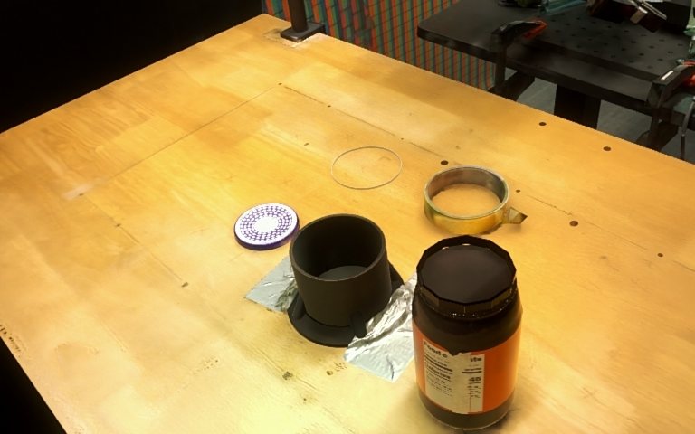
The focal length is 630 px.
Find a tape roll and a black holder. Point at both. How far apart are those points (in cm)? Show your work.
Tape roll: pixel (464, 221), depth: about 58.9 cm
Black holder: pixel (323, 270), depth: about 57.7 cm
Gap in the image plane: about 13.9 cm
Depth gap = 58.9 - 57.7 = 1.2 cm
Total distance = sqrt(gap in the image plane^2 + depth gap^2) = sqrt(13.9^2 + 1.2^2) = 14.0 cm
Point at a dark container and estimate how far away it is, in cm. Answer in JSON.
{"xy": [463, 313], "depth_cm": 37.3}
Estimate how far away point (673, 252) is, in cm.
55.4
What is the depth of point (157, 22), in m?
0.98
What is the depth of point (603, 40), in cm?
87.2
